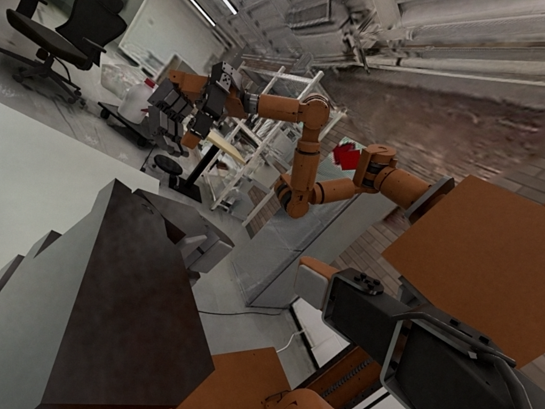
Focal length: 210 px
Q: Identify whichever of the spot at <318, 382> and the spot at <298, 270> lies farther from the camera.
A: spot at <318, 382>
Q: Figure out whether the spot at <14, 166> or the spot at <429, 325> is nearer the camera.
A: spot at <429, 325>
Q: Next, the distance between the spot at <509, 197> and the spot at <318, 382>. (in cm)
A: 85.3
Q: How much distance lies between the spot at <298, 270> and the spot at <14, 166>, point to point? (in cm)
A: 55.5
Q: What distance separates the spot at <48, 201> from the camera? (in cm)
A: 37.7
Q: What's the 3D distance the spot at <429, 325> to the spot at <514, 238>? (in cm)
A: 55.0
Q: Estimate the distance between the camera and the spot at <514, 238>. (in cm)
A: 43.1
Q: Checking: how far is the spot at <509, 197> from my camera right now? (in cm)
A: 45.9
